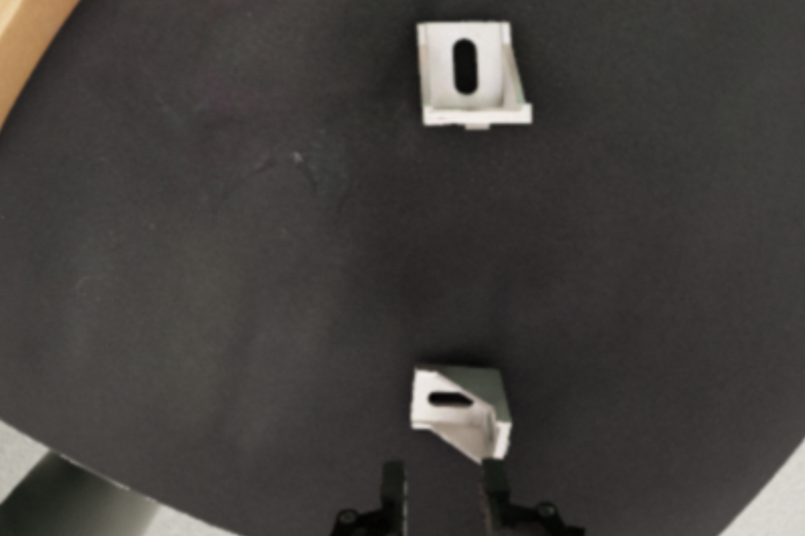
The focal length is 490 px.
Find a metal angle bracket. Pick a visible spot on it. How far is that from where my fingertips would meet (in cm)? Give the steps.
Where the fingertips would meet: pixel (443, 483), depth ≈ 17.4 cm
Metal angle bracket: pixel (486, 423), depth ≈ 22.8 cm
Ahead = object depth − fingertip depth = 22.8 − 17.4 = 5.4 cm
Right of the fingertips ≈ 2.4 cm
Down from the fingertips ≈ -1.3 cm
Distance = √(ahead² + right² + down²) = √(5.4² + 2.4² + (-1.3)²) = 6.1 cm
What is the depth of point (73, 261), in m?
0.21
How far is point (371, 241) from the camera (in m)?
0.20
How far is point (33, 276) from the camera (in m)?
0.21
